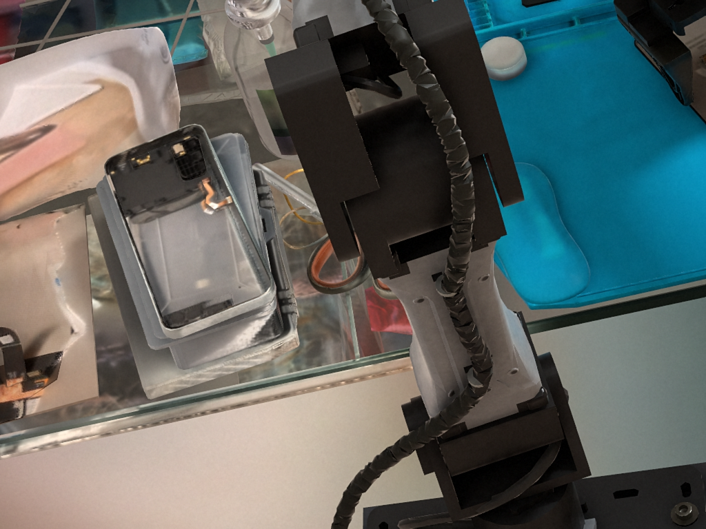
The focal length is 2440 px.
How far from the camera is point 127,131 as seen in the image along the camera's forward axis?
1.673 m

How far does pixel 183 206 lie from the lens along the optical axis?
1.605 meters

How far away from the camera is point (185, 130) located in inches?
64.59

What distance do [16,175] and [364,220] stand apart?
0.631 metres

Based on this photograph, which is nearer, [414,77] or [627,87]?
[414,77]

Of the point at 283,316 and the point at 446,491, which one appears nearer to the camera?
the point at 446,491

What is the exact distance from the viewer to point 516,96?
1667mm

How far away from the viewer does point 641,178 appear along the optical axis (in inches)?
62.70

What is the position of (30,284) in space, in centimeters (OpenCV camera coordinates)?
(-22.0, 1.3, 166.9)

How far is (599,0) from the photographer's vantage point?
1706mm

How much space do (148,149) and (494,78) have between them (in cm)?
24.3

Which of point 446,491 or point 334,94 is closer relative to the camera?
point 334,94

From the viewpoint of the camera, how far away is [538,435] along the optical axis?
4.369ft

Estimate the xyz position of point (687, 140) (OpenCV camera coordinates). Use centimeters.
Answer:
(22.0, -8.2, 160.4)

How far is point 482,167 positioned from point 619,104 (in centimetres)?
55.9

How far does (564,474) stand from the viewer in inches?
53.19

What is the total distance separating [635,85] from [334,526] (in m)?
0.437
